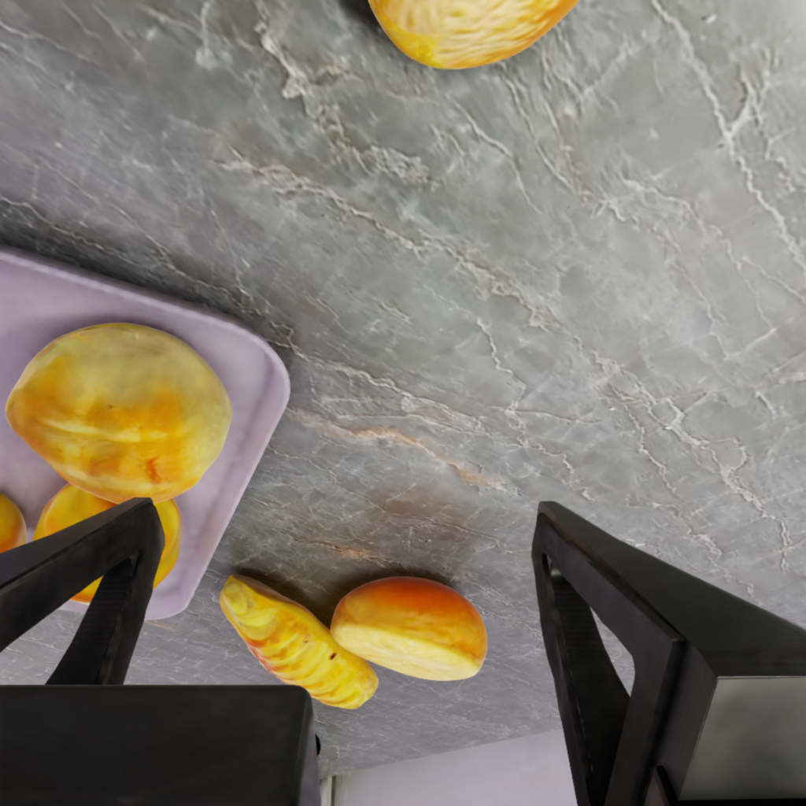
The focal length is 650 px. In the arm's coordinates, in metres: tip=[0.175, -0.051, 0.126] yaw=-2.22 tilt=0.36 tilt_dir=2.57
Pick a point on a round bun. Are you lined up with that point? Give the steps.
Round bun: pixel (422, 623)
Where the gripper would land: (356, 239)
Gap right in the picture ~ 0.026 m
Gap up in the picture ~ -0.223 m
Picture right, in the arm's axes = (cos(yaw), sin(yaw)) = (cos(-2.22), sin(-2.22)) = (-0.605, -0.797)
Picture up, in the arm's axes = (-sin(yaw), cos(yaw)) = (0.797, -0.605)
Move = gap right * picture right + gap up * picture up = 0.026 * (-0.605, -0.797) + (-0.223) * (0.797, -0.605) = (-0.193, 0.114) m
Goal = tip + move = (0.175, -0.051) + (-0.193, 0.114) = (-0.018, 0.063) m
Distance to move = sqrt((-0.193)**2 + 0.114**2) = 0.224 m
Lined up (within 0.02 m)? 0.224 >= 0.02, so no
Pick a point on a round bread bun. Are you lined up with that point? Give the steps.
Round bread bun: pixel (102, 388)
Where the gripper would land: (356, 239)
Gap right in the picture ~ -0.090 m
Gap up in the picture ~ -0.034 m
Picture right, in the arm's axes = (cos(yaw), sin(yaw)) = (cos(-2.22), sin(-2.22)) = (-0.605, -0.797)
Picture up, in the arm's axes = (-sin(yaw), cos(yaw)) = (0.797, -0.605)
Move = gap right * picture right + gap up * picture up = -0.090 * (-0.605, -0.797) + (-0.034) * (0.797, -0.605) = (0.027, 0.092) m
Goal = tip + move = (0.175, -0.051) + (0.027, 0.092) = (0.202, 0.041) m
Distance to move = sqrt(0.027**2 + 0.092**2) = 0.096 m
Lined up (within 0.02 m)? 0.096 >= 0.02, so no
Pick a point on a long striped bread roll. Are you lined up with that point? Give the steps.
Long striped bread roll: pixel (290, 644)
Where the gripper would land: (356, 239)
Gap right in the picture ~ -0.050 m
Gap up in the picture ~ -0.240 m
Picture right, in the arm's axes = (cos(yaw), sin(yaw)) = (cos(-2.22), sin(-2.22)) = (-0.605, -0.797)
Picture up, in the arm's axes = (-sin(yaw), cos(yaw)) = (0.797, -0.605)
Move = gap right * picture right + gap up * picture up = -0.050 * (-0.605, -0.797) + (-0.240) * (0.797, -0.605) = (-0.161, 0.185) m
Goal = tip + move = (0.175, -0.051) + (-0.161, 0.185) = (0.014, 0.134) m
Distance to move = sqrt((-0.161)**2 + 0.185**2) = 0.245 m
Lined up (within 0.02 m)? 0.245 >= 0.02, so no
